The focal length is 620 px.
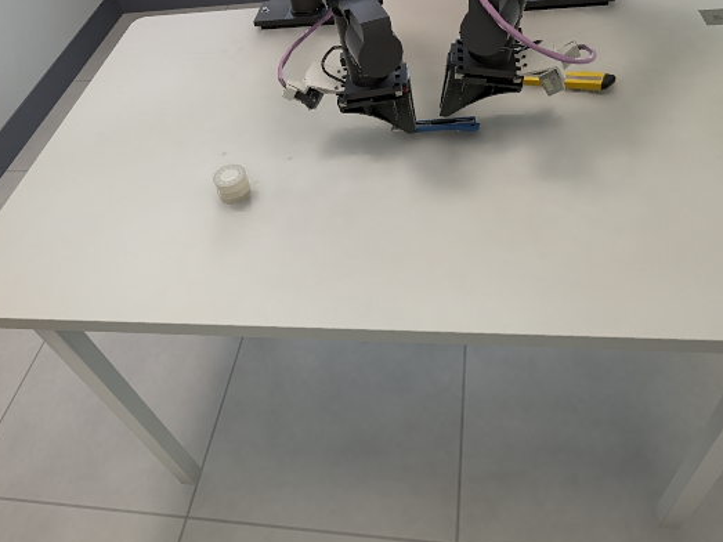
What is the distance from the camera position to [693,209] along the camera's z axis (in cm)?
76.6

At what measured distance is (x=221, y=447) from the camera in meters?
1.483

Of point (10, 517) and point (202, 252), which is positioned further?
point (10, 517)

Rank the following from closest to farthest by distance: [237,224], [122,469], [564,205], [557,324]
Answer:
1. [557,324]
2. [564,205]
3. [237,224]
4. [122,469]

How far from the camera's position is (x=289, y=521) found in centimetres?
134.3

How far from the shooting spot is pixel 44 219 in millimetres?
944

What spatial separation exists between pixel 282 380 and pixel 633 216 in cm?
103.1

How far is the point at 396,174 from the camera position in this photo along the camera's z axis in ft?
2.918

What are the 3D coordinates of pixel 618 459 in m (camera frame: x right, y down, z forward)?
(0.551, 0.404, 1.325)

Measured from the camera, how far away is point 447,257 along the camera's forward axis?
774 mm

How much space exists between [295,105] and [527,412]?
87.0 centimetres

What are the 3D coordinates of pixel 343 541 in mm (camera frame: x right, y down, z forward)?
(-38, 569, 1300)

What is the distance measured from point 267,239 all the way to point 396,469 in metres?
0.756

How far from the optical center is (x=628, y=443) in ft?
4.413

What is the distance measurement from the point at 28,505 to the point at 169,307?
100.1cm

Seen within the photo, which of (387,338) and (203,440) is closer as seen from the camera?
(387,338)

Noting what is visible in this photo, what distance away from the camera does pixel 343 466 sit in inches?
55.36
